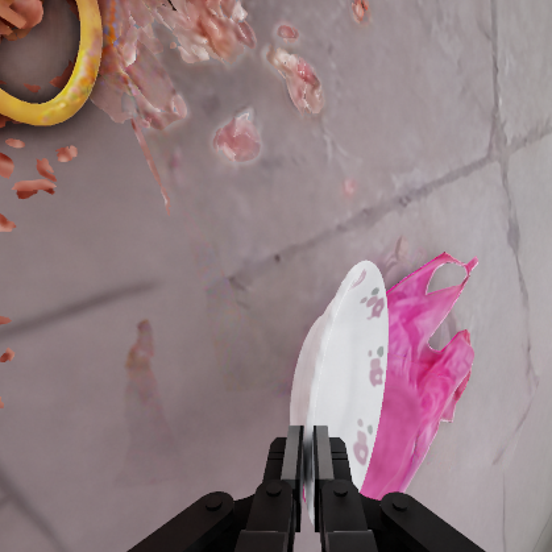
- how far between pixel <499, 206> and pixel <182, 523>
A: 50 cm B: 26 cm
- A: 50 cm
- Estimate the camera's range to pixel <125, 395>.
A: 20 cm B: 45 cm
- A: 20 cm
- Judging from the image, how far is pixel <125, 395> from pixel <120, 146>?
A: 21 cm B: 13 cm
- B: 13 cm
- depth of pixel <499, 206>
A: 89 cm B: 45 cm C: 174 cm D: 342 cm
- B: 45 cm
- Depth to pixel <182, 523>, please.
A: 17 cm B: 10 cm
- B: 10 cm
- Depth order question: does pixel <120, 146> come after pixel <244, 273> going away from the camera?
A: Yes B: No
- B: No
- What distance separates pixel <199, 403> from the camera?
A: 14 cm B: 6 cm C: 23 cm D: 9 cm
- C: 23 cm
- please estimate depth for pixel <165, 45>
A: 21 cm B: 29 cm
- A: 21 cm
